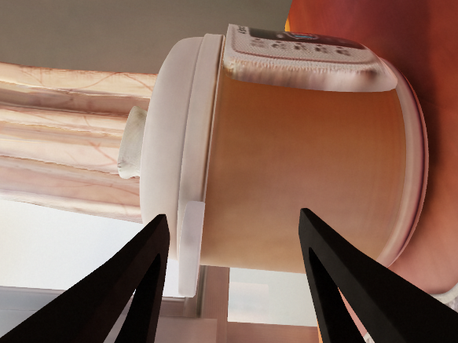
> Which way should I jog the tool to line it up with the surface at (300, 115), left or right?
right
> What would it take, sideways and vertically, for the arm to point at the surface at (215, 72) (inches)?
0.5 left / 1.1 up
> Robot, how far forward along the approach axis is the surface at (300, 115) from your fingertips (inches)? Just the number.
4.7
> what depth is the surface at (215, 72) at
In inches, please. Just the number.
8.9
